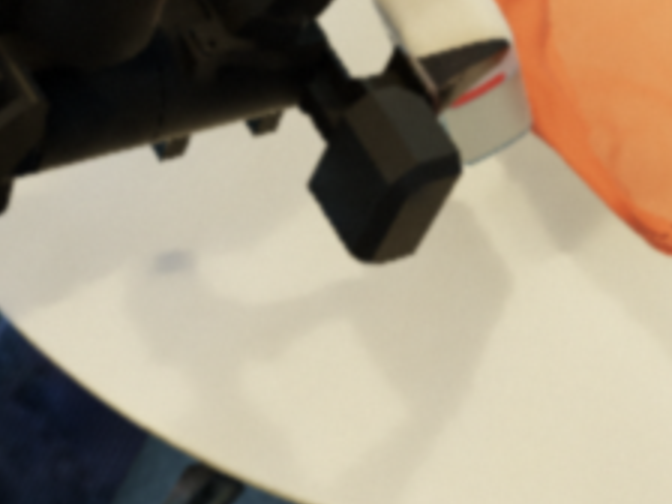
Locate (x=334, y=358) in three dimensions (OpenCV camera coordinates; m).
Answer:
(-0.001, 0.052, 0.876)

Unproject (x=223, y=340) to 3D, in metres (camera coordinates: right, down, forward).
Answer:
(-0.056, 0.044, 0.889)

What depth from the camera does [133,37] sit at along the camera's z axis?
22.83 inches

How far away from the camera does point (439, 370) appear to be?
34.05 inches

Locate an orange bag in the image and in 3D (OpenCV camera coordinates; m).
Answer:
[643, 4], at (0.157, -0.126, 0.913)

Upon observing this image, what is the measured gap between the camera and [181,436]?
2.871 ft

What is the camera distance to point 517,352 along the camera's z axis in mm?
861

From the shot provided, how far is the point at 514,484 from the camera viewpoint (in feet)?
2.753

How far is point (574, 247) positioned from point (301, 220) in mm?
138

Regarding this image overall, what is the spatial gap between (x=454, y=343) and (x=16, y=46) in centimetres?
35.6

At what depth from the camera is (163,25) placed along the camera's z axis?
24.47 inches

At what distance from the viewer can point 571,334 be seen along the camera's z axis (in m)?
0.860

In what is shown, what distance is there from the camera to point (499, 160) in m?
0.898
